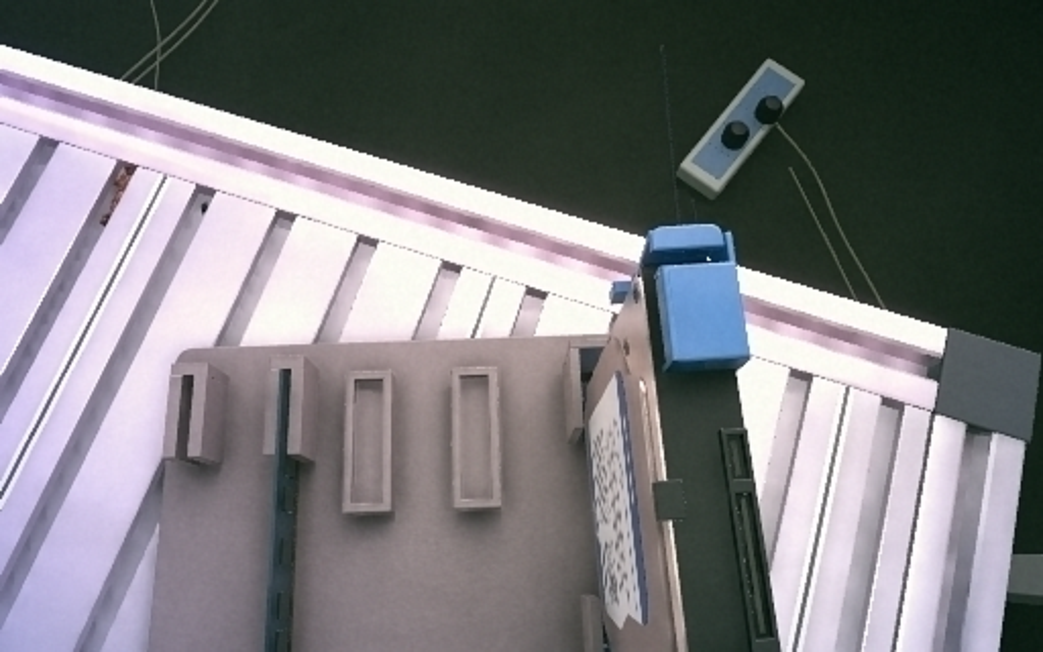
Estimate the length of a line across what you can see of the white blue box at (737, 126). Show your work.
True size ≈ 7.6 cm
Edges: (722, 114), (759, 143)
Size in the image = √((759 - 722)² + (143 - 114)²) = 47 px
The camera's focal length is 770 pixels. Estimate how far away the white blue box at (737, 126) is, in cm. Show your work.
Distance from the camera = focal length · true size / size in the image = 770 · 7.6 / 47 = 124.5 cm
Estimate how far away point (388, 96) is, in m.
1.29
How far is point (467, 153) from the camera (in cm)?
126.2
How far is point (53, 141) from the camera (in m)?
0.37
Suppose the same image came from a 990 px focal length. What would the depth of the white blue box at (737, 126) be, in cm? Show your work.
Distance from the camera = focal length · true size / size in the image = 990 · 7.6 / 47 = 160.1 cm
